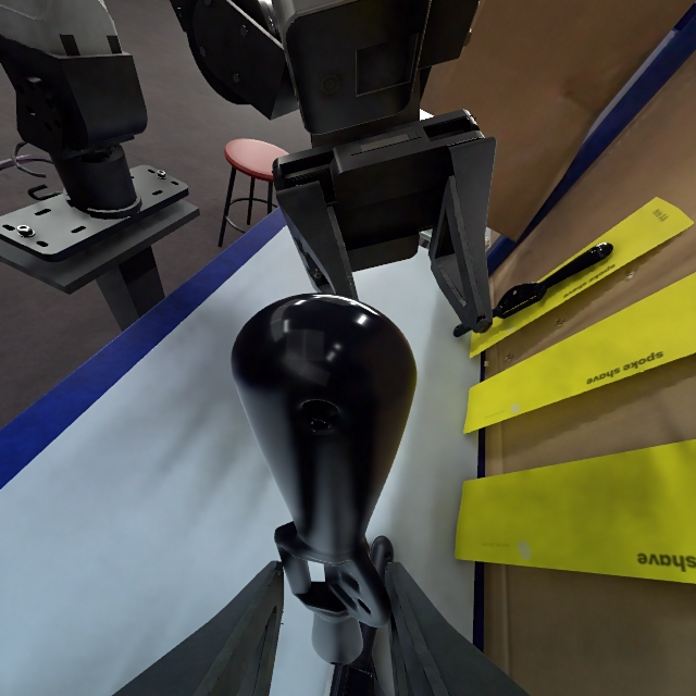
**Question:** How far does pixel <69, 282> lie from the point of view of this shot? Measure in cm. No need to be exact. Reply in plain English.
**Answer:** Close to 29 centimetres.

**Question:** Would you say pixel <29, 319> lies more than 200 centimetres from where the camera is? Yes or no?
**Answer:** No.

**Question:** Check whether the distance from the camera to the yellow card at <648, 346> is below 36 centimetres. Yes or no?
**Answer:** Yes.

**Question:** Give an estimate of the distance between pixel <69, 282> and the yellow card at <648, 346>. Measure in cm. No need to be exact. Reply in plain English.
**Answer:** Just about 53 centimetres.

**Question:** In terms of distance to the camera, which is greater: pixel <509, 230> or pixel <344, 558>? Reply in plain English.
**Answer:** It would be pixel <509, 230>.

